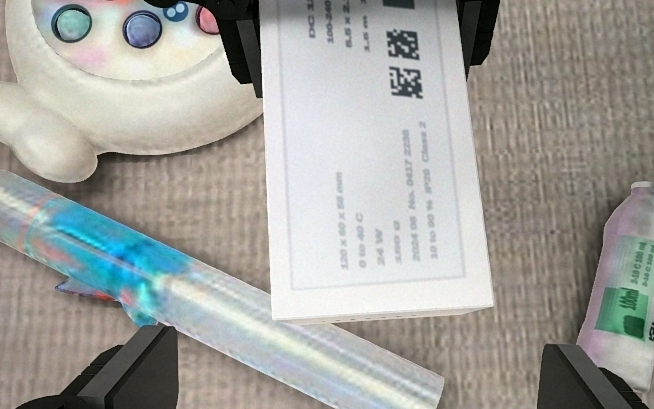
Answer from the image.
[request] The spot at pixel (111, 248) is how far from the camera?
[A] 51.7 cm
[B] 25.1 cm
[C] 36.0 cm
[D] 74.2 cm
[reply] [C]
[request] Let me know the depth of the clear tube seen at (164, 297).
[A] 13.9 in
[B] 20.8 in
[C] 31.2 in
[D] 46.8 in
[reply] [A]
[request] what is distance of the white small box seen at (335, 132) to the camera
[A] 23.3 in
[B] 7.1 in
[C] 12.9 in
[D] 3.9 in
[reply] [B]
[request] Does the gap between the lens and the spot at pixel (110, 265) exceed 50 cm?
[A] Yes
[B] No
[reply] [B]
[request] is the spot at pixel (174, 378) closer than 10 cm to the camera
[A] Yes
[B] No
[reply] [B]
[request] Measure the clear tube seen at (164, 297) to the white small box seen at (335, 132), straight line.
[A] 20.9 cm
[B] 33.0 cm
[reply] [A]
